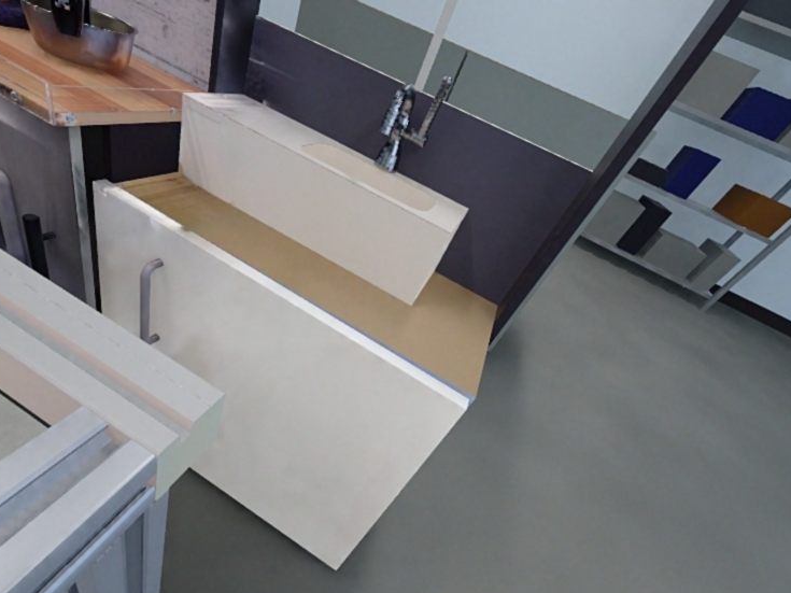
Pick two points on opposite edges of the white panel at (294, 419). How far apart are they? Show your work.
Real span ≈ 45.6 cm
Edge pixels: (101, 302), (404, 486)
Span in pixels = √((404 - 101)² + (486 - 302)²) = 354 px
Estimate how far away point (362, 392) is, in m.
0.39
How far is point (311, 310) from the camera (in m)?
0.38
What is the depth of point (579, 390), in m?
1.26
